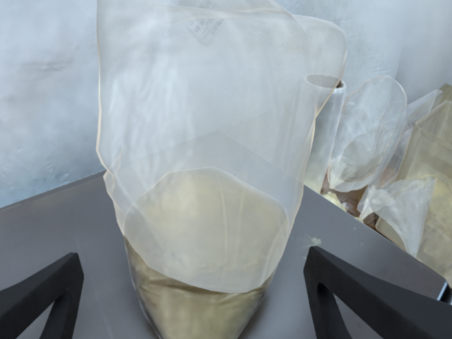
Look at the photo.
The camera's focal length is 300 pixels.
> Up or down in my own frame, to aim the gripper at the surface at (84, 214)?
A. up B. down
B
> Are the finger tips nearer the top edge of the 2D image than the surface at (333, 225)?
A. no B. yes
A
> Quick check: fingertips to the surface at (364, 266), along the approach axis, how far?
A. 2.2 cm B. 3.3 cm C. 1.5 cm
B
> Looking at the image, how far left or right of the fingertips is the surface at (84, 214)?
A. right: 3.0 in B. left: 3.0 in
B
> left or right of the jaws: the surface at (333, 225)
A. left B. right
B
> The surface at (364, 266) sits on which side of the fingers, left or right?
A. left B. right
B
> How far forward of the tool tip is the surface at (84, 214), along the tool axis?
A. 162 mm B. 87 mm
B
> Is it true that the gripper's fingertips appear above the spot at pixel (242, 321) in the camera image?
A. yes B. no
A
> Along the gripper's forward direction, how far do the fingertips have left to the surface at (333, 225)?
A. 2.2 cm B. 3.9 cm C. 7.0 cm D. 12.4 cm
C
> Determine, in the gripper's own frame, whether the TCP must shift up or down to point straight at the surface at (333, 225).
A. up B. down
B
